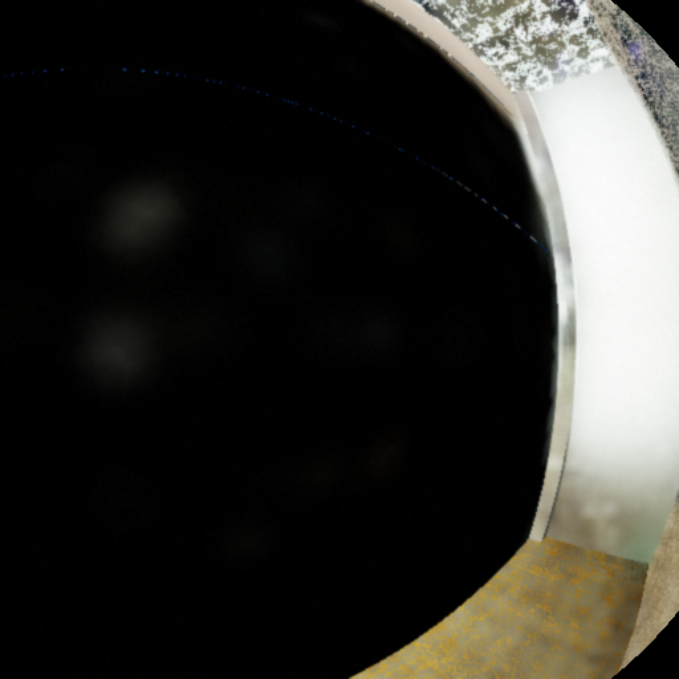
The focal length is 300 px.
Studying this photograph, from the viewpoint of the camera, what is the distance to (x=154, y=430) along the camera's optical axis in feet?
1.075

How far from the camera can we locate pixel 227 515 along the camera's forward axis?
374 mm

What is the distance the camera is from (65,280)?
26.1 cm

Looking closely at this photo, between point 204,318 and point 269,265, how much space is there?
0.122m

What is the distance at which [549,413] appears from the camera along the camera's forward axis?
1109mm

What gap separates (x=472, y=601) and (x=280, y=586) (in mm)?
980

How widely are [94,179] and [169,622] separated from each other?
71.1cm

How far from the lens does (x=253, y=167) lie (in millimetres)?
401

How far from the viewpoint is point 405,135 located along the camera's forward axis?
59.2cm

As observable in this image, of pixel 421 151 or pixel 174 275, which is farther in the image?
pixel 421 151

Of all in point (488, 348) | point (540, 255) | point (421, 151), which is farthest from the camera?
point (540, 255)

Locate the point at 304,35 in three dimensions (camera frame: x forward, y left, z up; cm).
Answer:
(43.8, 8.2, 71.2)

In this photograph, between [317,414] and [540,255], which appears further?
[540,255]

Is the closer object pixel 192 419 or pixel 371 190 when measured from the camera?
pixel 192 419

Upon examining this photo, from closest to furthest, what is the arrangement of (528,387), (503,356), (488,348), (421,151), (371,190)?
1. (371,190)
2. (421,151)
3. (488,348)
4. (503,356)
5. (528,387)

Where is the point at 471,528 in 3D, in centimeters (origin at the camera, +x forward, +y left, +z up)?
(75.3, -41.7, -59.8)

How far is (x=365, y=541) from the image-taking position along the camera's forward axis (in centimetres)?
51.7

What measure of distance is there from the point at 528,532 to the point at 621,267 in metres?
1.404

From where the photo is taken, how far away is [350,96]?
19.91 inches

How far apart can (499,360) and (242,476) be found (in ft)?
2.431

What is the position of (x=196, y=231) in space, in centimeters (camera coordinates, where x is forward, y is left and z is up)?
(36.0, 19.5, 14.8)

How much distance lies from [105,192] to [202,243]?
16.6cm

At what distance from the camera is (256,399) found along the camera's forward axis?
409mm
